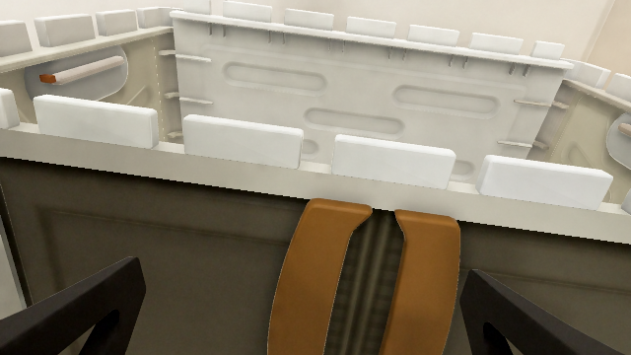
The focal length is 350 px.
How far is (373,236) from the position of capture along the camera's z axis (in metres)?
0.183

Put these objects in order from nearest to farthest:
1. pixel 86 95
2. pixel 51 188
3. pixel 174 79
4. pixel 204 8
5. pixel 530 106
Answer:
pixel 51 188 → pixel 86 95 → pixel 204 8 → pixel 530 106 → pixel 174 79

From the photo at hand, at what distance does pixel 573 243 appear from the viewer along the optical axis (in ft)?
0.577

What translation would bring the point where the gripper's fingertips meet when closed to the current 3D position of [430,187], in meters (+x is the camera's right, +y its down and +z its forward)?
(0.058, -0.026, 0.058)

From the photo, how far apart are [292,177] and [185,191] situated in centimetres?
5.6

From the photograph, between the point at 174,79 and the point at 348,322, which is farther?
the point at 174,79

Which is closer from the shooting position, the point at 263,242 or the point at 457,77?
the point at 263,242

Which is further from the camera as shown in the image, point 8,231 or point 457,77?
point 457,77

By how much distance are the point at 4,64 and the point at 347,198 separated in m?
0.230

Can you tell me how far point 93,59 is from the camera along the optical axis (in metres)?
0.303

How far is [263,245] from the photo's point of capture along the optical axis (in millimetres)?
190

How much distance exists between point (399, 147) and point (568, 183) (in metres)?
0.079

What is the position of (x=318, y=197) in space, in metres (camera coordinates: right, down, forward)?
(0.002, 0.010, 0.173)

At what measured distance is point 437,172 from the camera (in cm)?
16.3

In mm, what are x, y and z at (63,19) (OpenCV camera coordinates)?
(-198, -125, 277)

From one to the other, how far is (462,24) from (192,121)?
16.83 inches

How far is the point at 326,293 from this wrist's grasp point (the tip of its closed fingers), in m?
0.084

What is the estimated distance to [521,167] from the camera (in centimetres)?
15.9

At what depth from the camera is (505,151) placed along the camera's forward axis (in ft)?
1.520

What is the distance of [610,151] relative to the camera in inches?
13.40

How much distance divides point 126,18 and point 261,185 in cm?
29.9

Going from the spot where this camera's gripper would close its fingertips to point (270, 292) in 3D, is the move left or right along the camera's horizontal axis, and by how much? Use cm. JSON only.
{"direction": "left", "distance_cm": 2.3}

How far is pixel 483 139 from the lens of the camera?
0.456m

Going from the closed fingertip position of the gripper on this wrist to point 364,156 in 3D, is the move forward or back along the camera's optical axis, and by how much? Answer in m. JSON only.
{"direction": "forward", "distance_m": 0.054}

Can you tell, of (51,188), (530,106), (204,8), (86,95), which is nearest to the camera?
(51,188)

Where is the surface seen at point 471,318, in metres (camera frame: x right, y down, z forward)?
(0.046, 0.041, 0.103)

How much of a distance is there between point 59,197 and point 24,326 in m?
0.145
